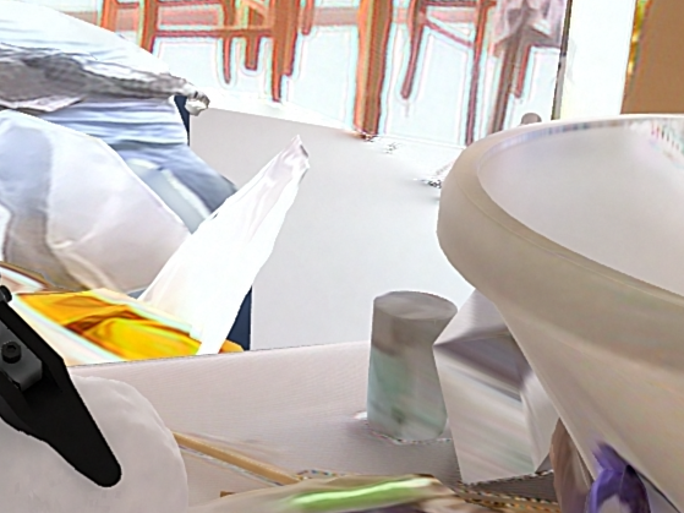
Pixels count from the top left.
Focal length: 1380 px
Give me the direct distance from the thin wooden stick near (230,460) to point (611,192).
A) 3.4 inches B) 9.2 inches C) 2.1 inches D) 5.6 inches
B) 9.2 inches
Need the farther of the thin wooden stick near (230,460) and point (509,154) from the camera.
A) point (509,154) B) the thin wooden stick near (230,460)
B) the thin wooden stick near (230,460)
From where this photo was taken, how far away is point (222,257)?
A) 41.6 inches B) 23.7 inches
A) 41.6 inches
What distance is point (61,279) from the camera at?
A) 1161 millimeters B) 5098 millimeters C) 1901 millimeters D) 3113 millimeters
A) 1161 millimeters
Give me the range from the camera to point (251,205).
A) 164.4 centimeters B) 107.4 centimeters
B) 107.4 centimeters
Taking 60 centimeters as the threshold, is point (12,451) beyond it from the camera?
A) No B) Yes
A) No
